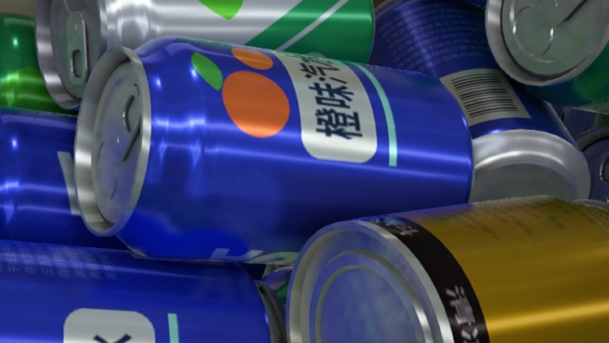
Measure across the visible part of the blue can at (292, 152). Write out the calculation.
Actual size ≈ 12.3 cm
Endpoints: (74, 143), (474, 161)
Size in pixels = √((474 - 74)² + (161 - 143)²) = 400 px
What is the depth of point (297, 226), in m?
0.285
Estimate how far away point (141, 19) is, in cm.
31.7
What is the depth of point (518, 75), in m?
0.343
